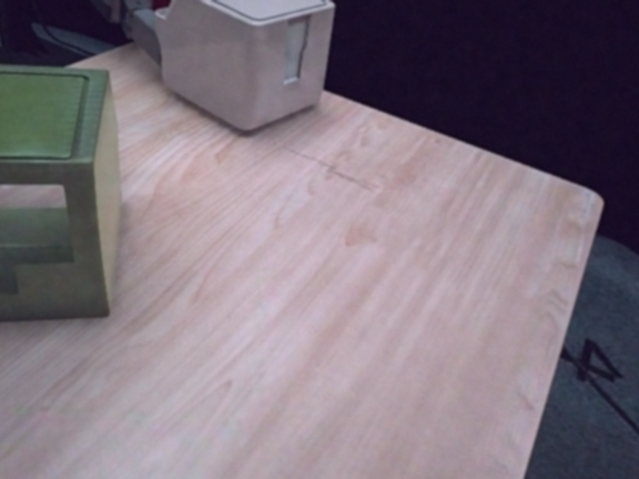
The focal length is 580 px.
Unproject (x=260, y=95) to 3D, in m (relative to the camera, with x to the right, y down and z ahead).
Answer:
(-0.060, -0.146, 0.592)

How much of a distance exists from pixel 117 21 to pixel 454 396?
57.9cm

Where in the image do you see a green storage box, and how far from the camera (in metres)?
[70,113], 0.358 metres

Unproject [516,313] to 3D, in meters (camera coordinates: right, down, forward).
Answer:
(0.156, 0.058, 0.467)

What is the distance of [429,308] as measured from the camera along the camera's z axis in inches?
17.95

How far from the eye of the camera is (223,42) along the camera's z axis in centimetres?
57.0

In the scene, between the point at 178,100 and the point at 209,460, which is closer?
the point at 209,460

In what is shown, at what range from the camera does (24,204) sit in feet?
1.57

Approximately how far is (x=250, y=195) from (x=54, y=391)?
24.8 cm

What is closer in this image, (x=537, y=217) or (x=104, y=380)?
(x=104, y=380)

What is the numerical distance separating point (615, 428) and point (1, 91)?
1.21m

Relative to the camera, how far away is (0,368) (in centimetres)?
35.7

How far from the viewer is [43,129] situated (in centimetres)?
34.0

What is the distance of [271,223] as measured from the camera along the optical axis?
50.9 cm

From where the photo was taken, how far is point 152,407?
352 mm

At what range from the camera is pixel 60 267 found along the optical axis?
0.36m

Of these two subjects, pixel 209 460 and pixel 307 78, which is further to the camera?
pixel 307 78

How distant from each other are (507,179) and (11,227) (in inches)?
18.84
